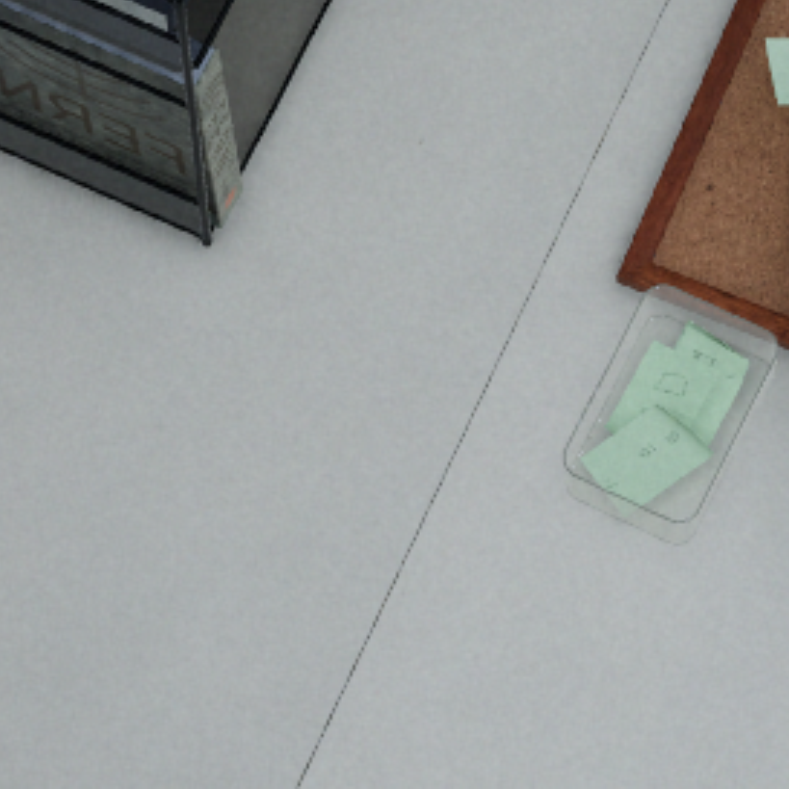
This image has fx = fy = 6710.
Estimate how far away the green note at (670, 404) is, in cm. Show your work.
True size ≈ 5.1 cm
Edges: (630, 383), (695, 418)
Size in pixels = √((695 - 630)² + (418 - 383)²) = 74 px
Distance from the camera = focal length · true size / size in pixels = 6710 · 5.1 / 74 = 462.4 cm
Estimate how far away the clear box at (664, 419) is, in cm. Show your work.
True size ≈ 15.9 cm
Edges: (615, 519), (720, 309)
Size in pixels = √((720 - 615)² + (519 - 309)²) = 235 px
Distance from the camera = focal length · true size / size in pixels = 6710 · 15.9 / 235 = 454.0 cm
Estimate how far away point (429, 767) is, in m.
4.454
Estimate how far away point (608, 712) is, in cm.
446.7
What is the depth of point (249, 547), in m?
4.509
